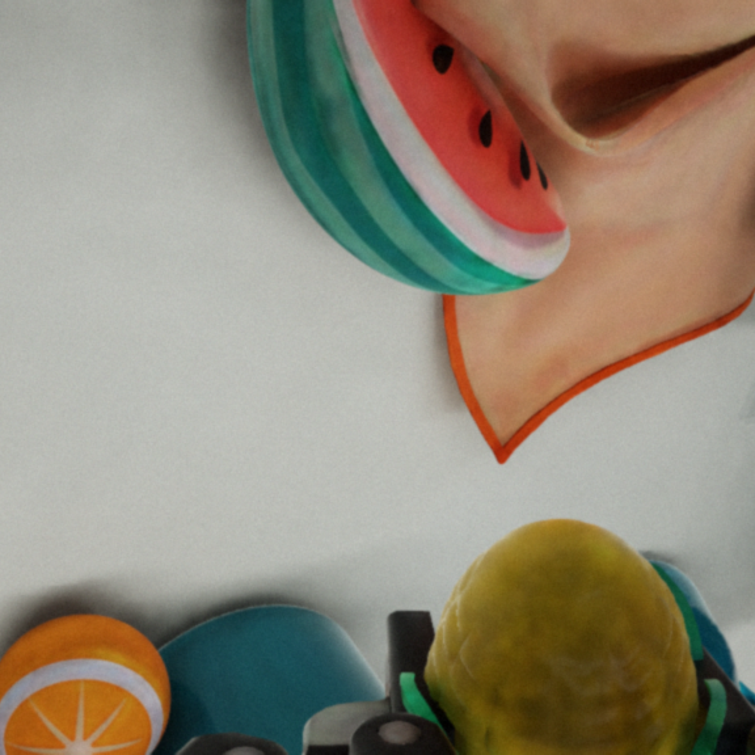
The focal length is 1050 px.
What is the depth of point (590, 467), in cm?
43.6
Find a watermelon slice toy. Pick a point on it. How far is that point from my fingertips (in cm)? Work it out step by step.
Where the fingertips would meet: at (528, 666), depth ~ 17.0 cm
Watermelon slice toy: at (329, 79), depth ~ 24.1 cm
Forward = object depth - fingertip depth = 24.1 - 17.0 = 7.1 cm
Right of the fingertips ~ -3.3 cm
Down from the fingertips ~ -11.5 cm
Distance = sqrt(forward**2 + right**2 + down**2) = sqrt(7.1**2 + (-3.3)**2 + (-11.5)**2) = 13.9 cm
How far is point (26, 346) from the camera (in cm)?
28.9
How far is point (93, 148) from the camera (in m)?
0.27
